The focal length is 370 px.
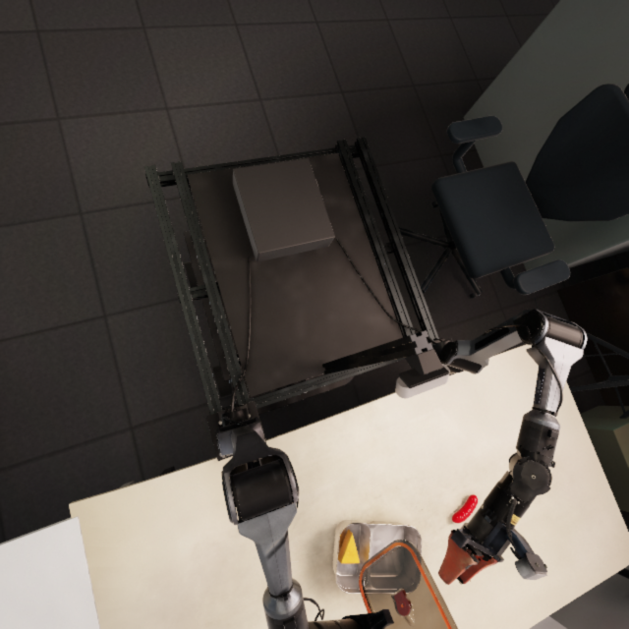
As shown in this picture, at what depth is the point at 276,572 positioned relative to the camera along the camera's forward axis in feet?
1.63

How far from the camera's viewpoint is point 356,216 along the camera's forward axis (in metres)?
1.16

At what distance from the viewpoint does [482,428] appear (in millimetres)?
1089

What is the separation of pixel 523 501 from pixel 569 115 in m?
1.53

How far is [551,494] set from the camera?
1.09 metres

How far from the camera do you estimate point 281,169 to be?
1060 millimetres

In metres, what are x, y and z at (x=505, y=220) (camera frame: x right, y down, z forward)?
(0.841, -0.413, 1.607)

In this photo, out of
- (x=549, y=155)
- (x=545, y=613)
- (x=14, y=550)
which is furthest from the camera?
(x=549, y=155)

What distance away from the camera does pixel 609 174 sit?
139.5 centimetres

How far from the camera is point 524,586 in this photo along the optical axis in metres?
1.02

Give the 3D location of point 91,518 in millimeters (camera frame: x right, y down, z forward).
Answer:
(-500, 458, 821)

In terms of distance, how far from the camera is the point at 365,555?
90.6 cm

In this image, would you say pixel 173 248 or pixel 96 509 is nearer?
pixel 96 509

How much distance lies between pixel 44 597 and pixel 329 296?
94.6 cm

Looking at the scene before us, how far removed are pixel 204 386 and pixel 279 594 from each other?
1.742ft

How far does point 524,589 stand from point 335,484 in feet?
2.03

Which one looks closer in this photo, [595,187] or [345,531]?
[345,531]
